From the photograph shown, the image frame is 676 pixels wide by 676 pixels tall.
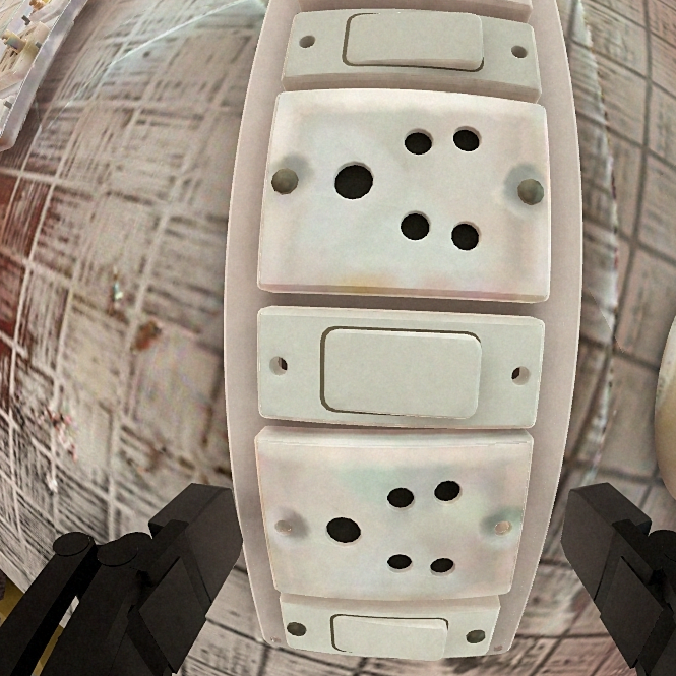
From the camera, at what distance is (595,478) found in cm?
8.4

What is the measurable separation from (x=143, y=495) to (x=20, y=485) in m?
0.085

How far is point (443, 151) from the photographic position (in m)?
0.062

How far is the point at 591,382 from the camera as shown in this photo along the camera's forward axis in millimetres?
83

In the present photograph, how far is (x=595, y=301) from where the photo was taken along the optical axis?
83 mm

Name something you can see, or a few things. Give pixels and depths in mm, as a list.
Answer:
- white switch module (445, 365): 64 mm
- white socket module (444, 530): 68 mm

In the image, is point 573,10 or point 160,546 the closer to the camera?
point 160,546

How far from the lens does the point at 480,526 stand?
6.7 centimetres

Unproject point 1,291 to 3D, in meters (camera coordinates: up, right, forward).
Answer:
(0.019, -0.149, 0.117)

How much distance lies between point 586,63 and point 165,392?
0.170 metres

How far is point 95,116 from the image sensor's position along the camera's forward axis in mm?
107

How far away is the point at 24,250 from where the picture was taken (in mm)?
113

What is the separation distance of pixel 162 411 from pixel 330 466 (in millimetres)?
61

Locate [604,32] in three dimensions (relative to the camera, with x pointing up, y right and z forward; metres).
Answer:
(0.112, 0.090, 0.076)

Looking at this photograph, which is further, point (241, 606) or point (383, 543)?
point (241, 606)

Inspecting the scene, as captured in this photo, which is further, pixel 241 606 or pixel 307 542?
pixel 241 606

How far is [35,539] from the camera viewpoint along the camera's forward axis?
0.395 ft

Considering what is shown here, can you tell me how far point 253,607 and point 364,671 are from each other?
47 millimetres
